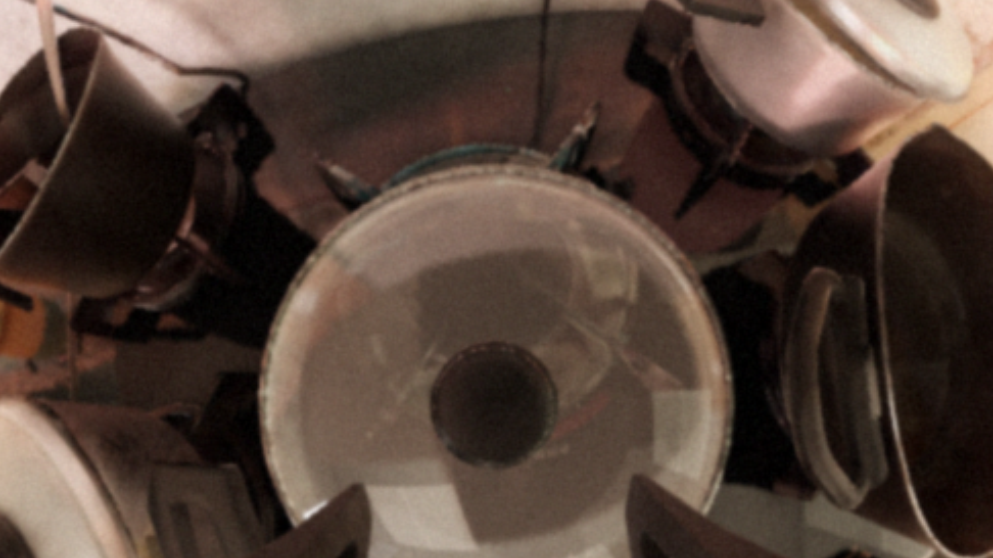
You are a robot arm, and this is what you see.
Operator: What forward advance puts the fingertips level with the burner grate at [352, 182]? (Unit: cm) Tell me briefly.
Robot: 17.4 centimetres more.
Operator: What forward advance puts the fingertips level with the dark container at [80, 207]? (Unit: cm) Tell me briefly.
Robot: 7.8 centimetres more.
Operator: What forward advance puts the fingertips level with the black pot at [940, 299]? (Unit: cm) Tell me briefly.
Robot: 13.7 centimetres more.
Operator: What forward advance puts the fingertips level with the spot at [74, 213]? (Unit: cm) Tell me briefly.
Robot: 7.5 centimetres more.
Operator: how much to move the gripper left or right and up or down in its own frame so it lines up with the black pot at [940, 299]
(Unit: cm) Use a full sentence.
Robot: The gripper should go 34.9 centimetres to the right and 2.0 centimetres up.
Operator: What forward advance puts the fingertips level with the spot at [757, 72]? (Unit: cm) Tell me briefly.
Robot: 16.5 centimetres more.
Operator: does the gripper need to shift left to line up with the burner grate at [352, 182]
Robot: yes
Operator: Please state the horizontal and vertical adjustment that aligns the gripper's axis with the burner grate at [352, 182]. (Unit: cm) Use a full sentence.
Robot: Move the gripper 8.2 centimetres to the left and 6.6 centimetres up.
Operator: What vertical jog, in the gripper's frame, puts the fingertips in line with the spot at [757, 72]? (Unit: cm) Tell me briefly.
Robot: Move the gripper 14.4 centimetres up.
